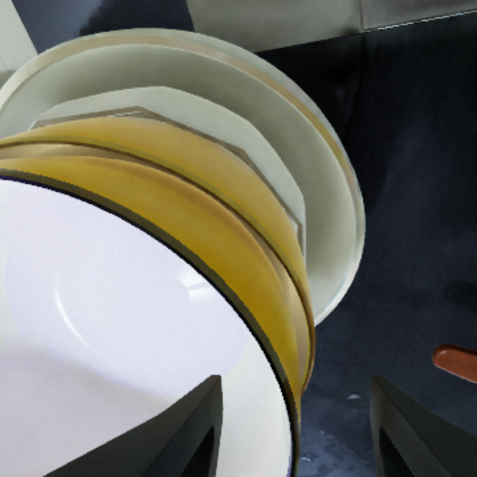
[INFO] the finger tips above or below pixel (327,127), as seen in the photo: below
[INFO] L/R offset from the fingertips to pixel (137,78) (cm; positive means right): -7
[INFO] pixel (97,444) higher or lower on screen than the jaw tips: lower
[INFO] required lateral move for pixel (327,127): right
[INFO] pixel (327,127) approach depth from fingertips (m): 0.06
